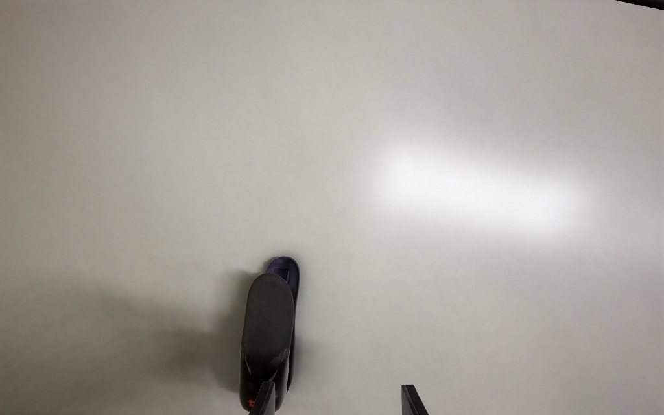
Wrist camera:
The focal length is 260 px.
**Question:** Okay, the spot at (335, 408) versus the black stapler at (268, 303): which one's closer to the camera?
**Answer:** black stapler at (268, 303)

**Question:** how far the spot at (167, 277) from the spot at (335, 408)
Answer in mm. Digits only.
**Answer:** 214

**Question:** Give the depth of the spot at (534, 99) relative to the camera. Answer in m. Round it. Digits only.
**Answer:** 0.28

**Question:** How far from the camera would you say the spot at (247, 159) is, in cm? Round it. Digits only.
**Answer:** 27

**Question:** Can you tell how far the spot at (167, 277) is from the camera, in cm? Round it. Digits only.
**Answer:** 27

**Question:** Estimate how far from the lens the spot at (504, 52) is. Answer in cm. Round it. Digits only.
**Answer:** 28

